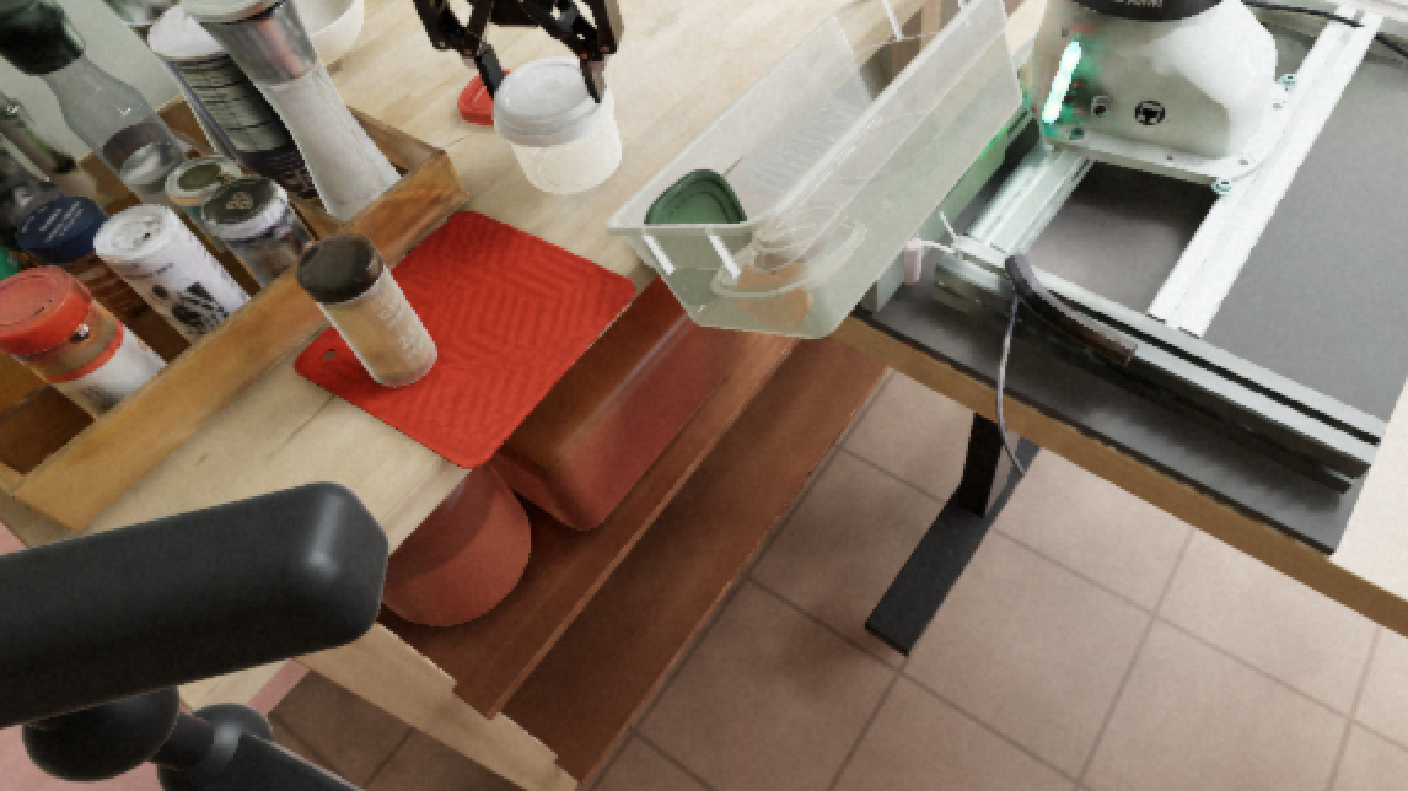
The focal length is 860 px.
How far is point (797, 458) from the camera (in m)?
1.441
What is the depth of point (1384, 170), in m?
0.739
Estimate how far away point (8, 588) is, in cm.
18.0
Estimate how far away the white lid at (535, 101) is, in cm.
64.7
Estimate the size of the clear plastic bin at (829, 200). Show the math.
True span ~ 34.1 cm
Edge pixels: (684, 306), (1004, 11)
Span in pixels = sqrt((1004 - 684)**2 + (306 - 11)**2) = 435 px
